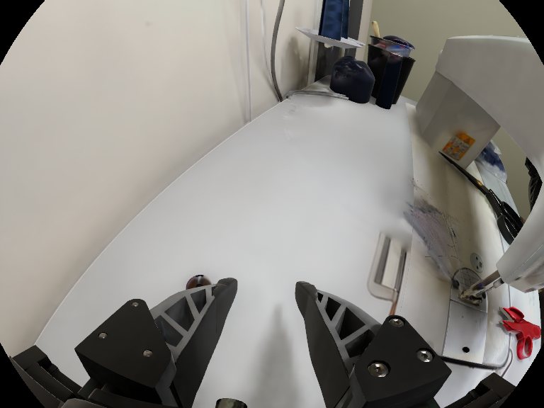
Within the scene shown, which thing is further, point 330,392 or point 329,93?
point 329,93

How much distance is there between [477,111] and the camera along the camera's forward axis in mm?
181

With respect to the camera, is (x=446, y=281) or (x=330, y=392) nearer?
(x=330, y=392)

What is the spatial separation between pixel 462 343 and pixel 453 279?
0.066m

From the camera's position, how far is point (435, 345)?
10.6 centimetres

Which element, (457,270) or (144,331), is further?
(457,270)

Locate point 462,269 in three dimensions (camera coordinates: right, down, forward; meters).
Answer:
(0.199, 0.069, 0.149)

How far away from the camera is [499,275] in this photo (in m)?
0.091

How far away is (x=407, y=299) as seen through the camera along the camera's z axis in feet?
0.448

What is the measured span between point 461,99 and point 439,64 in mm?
175

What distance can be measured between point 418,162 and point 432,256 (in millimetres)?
169

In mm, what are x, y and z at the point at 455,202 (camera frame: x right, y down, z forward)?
(253, -1, 212)

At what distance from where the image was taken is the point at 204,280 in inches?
5.51

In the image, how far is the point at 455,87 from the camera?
20.5 cm

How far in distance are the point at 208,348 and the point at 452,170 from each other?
15.88 inches

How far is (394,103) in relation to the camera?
1.418 ft

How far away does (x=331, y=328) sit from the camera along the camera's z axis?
0.199 feet

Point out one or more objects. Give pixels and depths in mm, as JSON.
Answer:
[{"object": "black scissors", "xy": [506, 217], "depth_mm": 177}, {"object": "grey cable", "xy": [276, 86], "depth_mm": 345}, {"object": "sewing machine slide plate", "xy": [472, 331], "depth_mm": 105}, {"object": "slim dark navy cylinder", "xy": [392, 60], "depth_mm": 318}]
